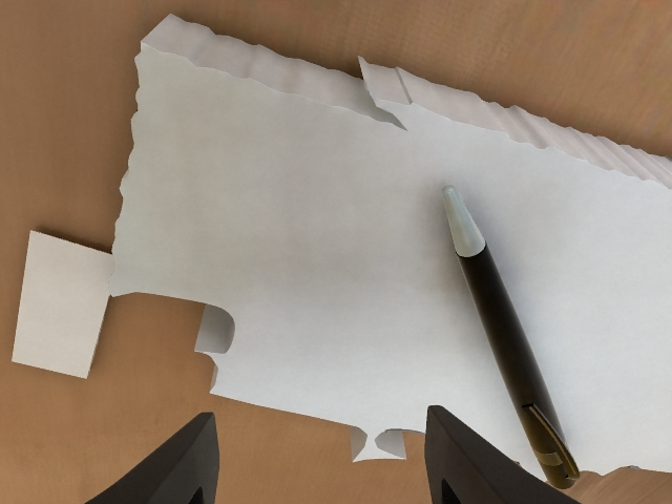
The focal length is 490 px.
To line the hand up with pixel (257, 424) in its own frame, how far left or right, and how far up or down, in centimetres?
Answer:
2.9 centimetres left / 8.1 centimetres down
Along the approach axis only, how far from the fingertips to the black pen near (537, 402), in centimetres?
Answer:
4.1 centimetres
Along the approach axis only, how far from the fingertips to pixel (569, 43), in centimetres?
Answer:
5.4 centimetres
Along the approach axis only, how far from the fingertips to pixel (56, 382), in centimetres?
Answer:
8.7 centimetres
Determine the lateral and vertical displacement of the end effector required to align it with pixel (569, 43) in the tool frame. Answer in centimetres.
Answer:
6.6 centimetres right / 7.9 centimetres up
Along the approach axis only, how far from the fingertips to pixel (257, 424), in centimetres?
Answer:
9.6 centimetres
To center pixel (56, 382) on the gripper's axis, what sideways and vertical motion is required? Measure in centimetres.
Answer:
10.9 centimetres left / 4.9 centimetres down
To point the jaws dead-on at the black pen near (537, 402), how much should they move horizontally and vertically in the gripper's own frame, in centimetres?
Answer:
6.9 centimetres right / 2.7 centimetres down
